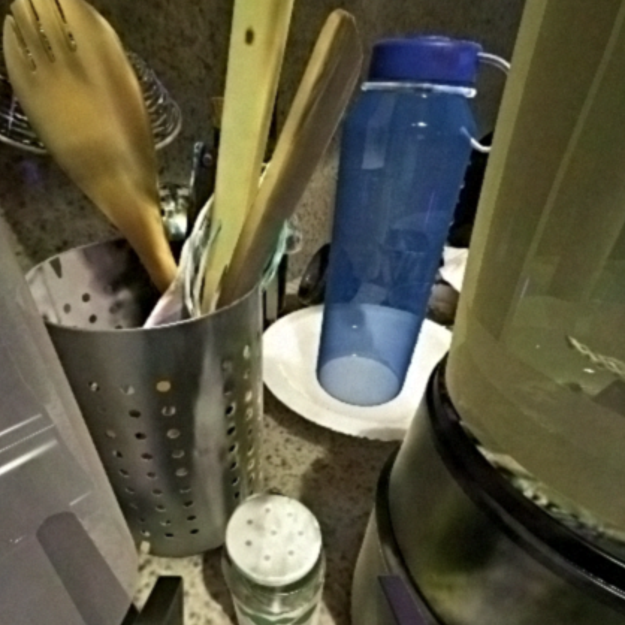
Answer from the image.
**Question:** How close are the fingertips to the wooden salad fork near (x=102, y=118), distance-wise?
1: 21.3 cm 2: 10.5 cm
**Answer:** 1

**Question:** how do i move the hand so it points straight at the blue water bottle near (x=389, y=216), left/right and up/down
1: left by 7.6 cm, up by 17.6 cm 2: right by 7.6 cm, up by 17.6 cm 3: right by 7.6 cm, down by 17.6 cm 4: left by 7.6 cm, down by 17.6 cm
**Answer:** 2

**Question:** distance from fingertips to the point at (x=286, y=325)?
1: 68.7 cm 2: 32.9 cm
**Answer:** 2

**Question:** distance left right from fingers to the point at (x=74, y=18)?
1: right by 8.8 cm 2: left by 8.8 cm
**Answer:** 2

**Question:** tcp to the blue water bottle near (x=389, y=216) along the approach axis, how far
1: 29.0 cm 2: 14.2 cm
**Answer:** 2

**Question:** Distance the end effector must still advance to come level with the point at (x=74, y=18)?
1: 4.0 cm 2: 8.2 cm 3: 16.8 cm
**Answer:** 1

